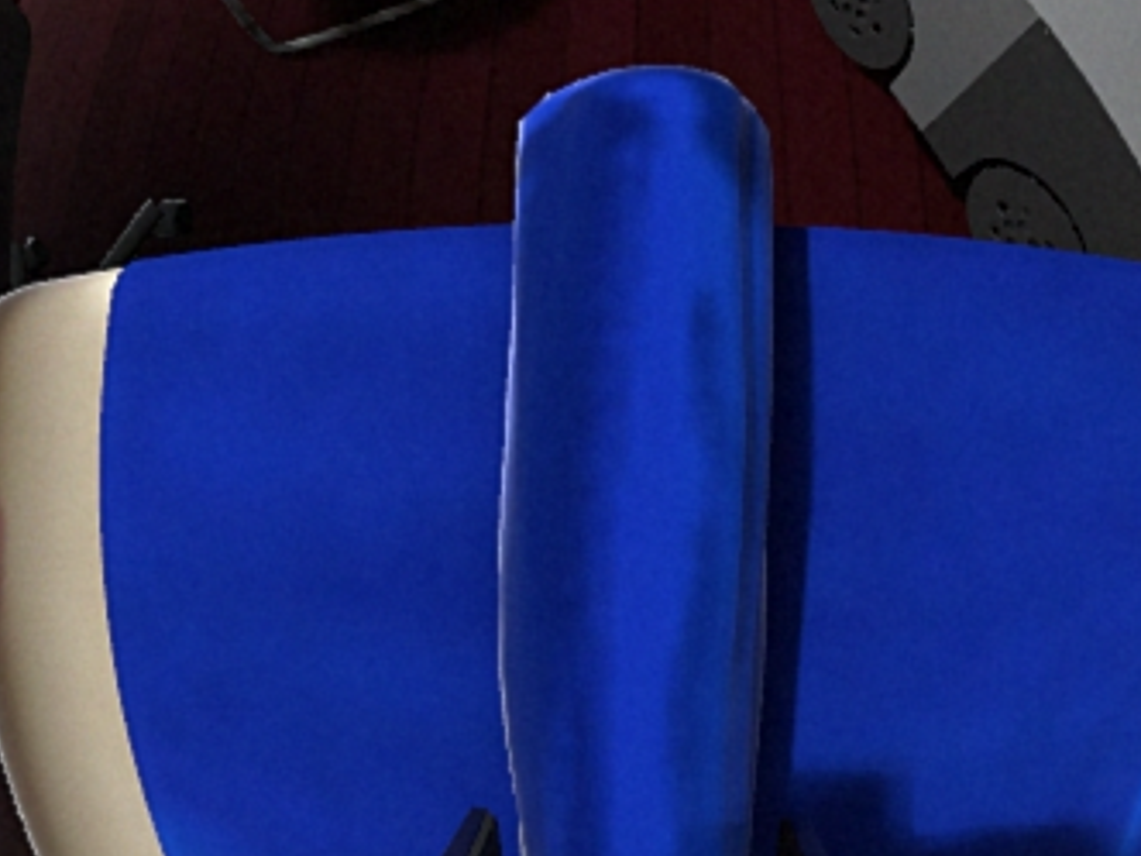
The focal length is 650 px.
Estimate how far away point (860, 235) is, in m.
0.152
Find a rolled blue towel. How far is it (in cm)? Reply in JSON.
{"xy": [630, 589], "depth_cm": 10.0}
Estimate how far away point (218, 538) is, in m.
0.141
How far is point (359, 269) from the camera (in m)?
0.144
